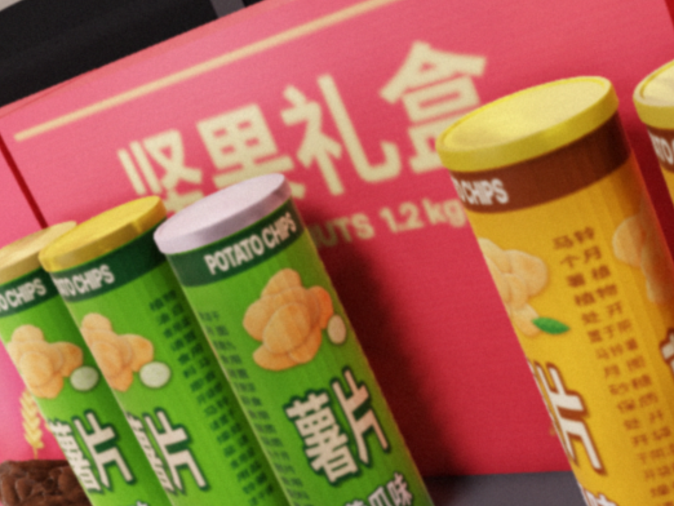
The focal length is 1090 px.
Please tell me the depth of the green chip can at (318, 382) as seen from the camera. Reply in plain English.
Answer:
Its depth is about 54.0 centimeters.
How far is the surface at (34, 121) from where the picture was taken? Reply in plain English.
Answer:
Roughly 66.0 centimeters from the viewpoint.
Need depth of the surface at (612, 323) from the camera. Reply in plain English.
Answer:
Its depth is about 43.3 centimeters.
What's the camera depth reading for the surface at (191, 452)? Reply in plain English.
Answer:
Depth: 59.7 centimeters.
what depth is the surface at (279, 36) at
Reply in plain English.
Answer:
Looks like 54.3 centimeters.
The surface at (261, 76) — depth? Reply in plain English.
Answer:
Looks like 56.0 centimeters.
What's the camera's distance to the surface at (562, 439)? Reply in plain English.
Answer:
I'd say 47.9 centimeters.
